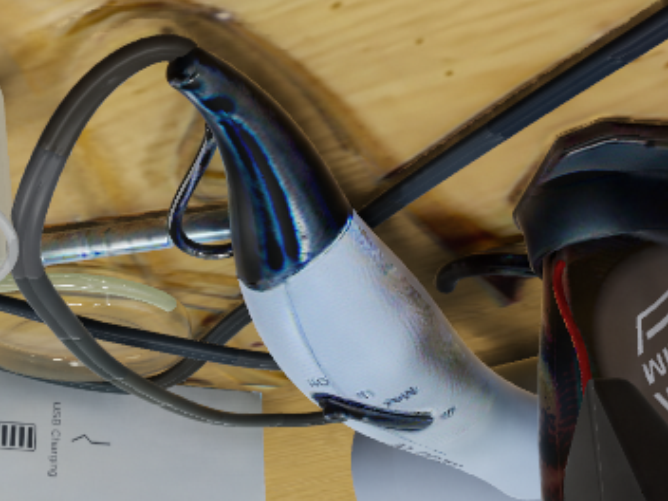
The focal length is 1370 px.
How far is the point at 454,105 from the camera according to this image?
0.950 feet

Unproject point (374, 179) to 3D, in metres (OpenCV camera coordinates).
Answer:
(0.009, -0.016, 0.318)

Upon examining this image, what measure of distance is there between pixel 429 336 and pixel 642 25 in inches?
3.75

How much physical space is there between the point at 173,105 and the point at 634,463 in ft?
0.661

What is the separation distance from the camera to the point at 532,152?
0.310m

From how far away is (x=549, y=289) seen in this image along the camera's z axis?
0.316m

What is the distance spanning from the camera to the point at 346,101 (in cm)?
28.6

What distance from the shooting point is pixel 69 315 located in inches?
11.55

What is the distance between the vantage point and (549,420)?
0.992 ft

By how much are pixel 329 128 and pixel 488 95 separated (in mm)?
35

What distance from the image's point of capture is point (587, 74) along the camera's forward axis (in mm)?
271

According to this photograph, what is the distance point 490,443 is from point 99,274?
0.110m

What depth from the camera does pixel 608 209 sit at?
1.016ft

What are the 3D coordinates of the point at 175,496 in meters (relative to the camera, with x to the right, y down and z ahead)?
(-0.049, 0.075, 0.423)

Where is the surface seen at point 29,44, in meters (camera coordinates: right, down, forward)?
(-0.059, -0.040, 0.261)

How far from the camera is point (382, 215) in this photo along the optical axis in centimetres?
32.4
